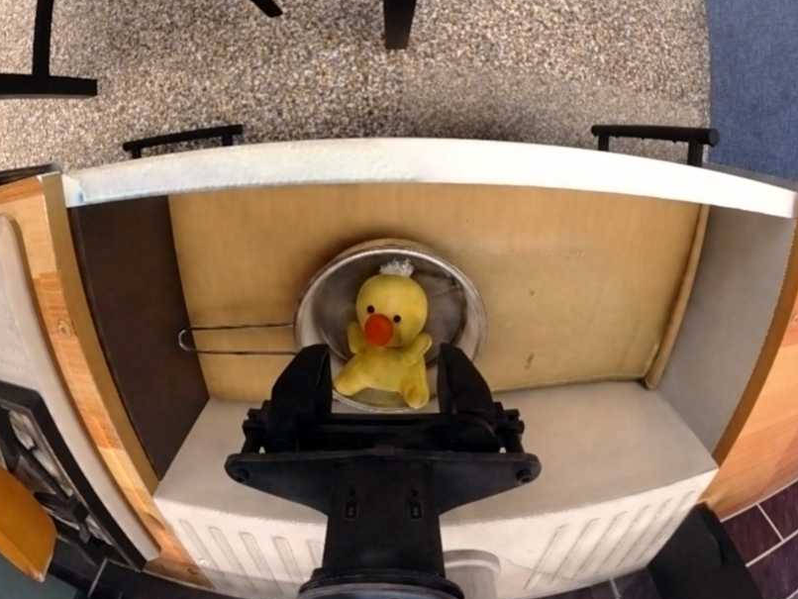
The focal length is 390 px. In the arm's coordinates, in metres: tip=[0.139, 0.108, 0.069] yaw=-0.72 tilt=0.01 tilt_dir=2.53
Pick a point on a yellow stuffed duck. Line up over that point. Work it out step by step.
Yellow stuffed duck: at (397, 307)
Spot straight below the gripper: (384, 345)
Gap right in the image ≈ 0.007 m
Gap up in the image ≈ 0.018 m
Image right, in the arm's axes = (cos(yaw), sin(yaw)) = (cos(-0.72), sin(-0.72)) = (0.752, -0.659)
Image up, in the arm's axes = (-sin(yaw), cos(yaw)) = (0.659, 0.752)
Move = gap right × image right + gap up × image up = 0.007 × (0.752, -0.659) + 0.018 × (0.659, 0.752) = (0.017, 0.009) m
Target = tip + move = (0.139, 0.108) + (0.017, 0.009) = (0.156, 0.117) m
Distance to move = √(0.017² + 0.009²) = 0.019 m
Lined up before moving (within 0.02 m)? 0.019 < 0.02, so yes
